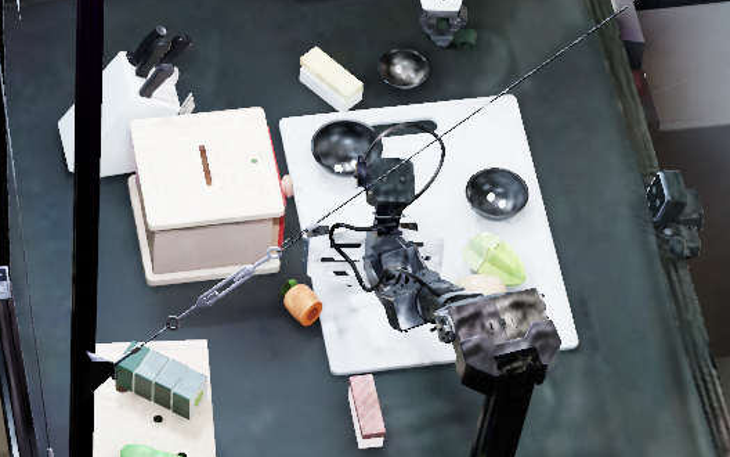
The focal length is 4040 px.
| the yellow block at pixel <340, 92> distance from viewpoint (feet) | 15 |
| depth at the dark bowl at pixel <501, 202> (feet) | 15 |
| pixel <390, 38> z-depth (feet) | 15 |
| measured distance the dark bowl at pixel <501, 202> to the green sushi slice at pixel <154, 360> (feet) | 2 |
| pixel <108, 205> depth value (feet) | 15 |
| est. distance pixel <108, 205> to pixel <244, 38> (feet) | 1 |
